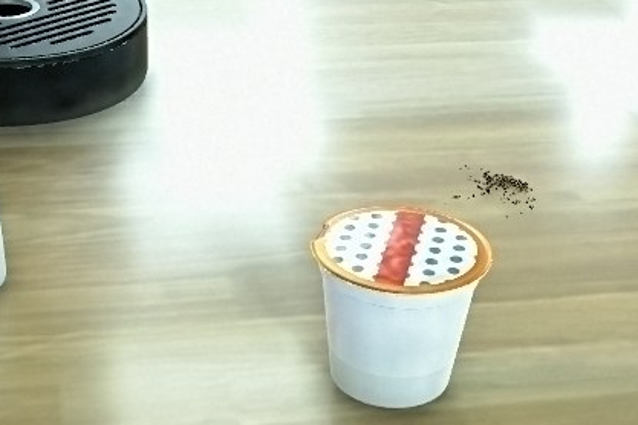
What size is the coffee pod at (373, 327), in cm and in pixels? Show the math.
Actual size ≈ 5.9 cm
Opposite edges: (349, 395), (417, 206)
Size in the image = √((417 - 349)² + (395 - 206)²) = 201 px
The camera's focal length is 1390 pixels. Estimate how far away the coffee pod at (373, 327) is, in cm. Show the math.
Distance from the camera = focal length × actual size / size in the image = 1390 × 5.9 / 201 = 40.8 cm
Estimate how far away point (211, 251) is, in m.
0.47
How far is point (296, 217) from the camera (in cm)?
49.6
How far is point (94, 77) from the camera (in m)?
0.56
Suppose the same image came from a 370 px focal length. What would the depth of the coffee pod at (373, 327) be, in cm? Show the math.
Distance from the camera = focal length × actual size / size in the image = 370 × 5.9 / 201 = 10.9 cm
